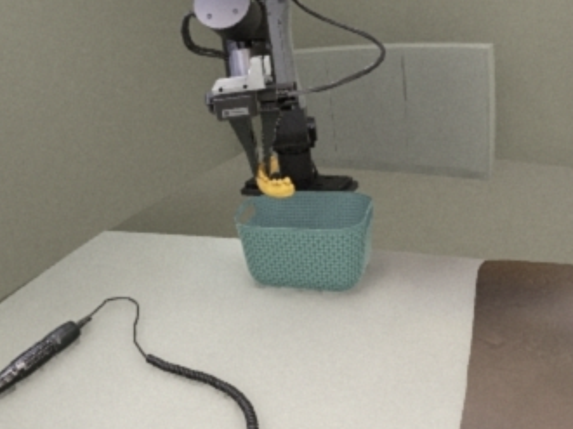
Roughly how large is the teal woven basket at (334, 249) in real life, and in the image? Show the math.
Physical span ≈ 15.3 cm
Opposite edges: (241, 241), (371, 241)
Span in the image = 371 - 241 = 130 px
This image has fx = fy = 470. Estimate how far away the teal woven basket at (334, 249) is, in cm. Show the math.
Distance = focal length · physical span / span in the image = 470 · 15.3 / 130 = 55.3 cm
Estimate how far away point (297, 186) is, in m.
0.83
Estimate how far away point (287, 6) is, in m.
0.68
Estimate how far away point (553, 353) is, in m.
0.39
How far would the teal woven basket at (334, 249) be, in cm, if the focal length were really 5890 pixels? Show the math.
Distance = focal length · physical span / span in the image = 5890 · 15.3 / 130 = 693.2 cm
